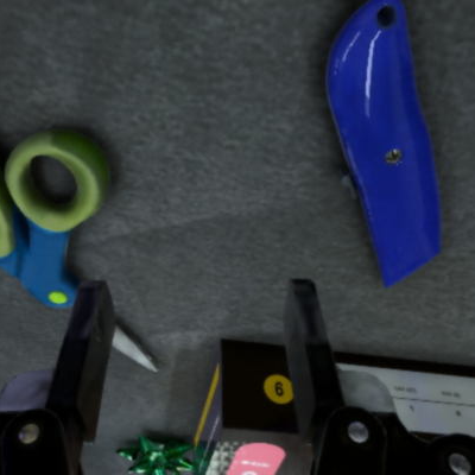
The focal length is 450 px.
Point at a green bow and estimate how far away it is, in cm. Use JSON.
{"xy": [162, 453], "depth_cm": 35.1}
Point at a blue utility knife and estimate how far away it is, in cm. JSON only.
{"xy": [360, 114], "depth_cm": 16.1}
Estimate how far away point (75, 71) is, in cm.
17.0
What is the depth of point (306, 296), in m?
0.121
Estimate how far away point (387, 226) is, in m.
0.199
